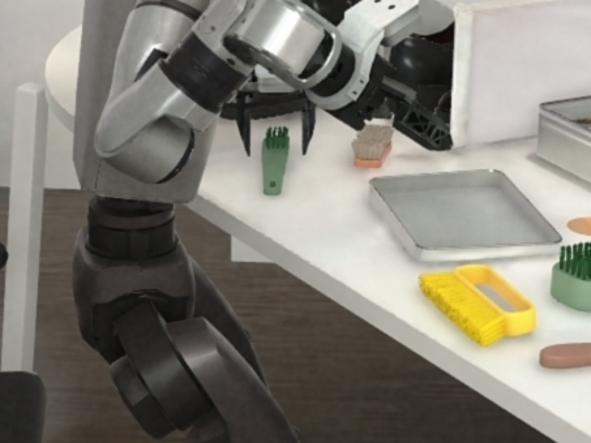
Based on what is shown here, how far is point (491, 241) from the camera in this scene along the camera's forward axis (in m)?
1.984

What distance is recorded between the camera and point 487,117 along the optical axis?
7.470 feet

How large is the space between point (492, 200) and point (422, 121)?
56.1 centimetres

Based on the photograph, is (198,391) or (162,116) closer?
(162,116)

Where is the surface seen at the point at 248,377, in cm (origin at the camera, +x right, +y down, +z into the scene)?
(-4.5, 15.0, 181.0)

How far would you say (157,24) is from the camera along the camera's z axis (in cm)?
159.6

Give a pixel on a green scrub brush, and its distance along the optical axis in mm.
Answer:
[578,285], 1808 mm

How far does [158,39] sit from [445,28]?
0.920 m

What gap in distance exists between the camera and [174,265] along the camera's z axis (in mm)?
1845

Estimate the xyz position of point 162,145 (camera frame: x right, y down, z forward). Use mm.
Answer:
(-110, -63, 1555)

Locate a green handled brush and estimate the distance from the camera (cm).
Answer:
(277, 170), 217.5 cm

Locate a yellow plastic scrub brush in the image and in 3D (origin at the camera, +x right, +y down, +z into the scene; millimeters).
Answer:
(479,323), at (170, 95, 1739)

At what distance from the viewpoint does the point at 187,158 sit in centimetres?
157.6

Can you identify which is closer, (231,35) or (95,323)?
(231,35)

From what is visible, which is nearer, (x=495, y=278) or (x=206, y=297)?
(x=495, y=278)

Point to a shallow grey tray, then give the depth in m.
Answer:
[488, 200], 2.105 m

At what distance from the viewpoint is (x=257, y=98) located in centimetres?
237.4

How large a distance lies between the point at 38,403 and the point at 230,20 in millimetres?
956

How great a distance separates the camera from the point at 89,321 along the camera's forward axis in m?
1.860

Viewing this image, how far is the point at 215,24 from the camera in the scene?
1.524m

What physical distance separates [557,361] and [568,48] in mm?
705
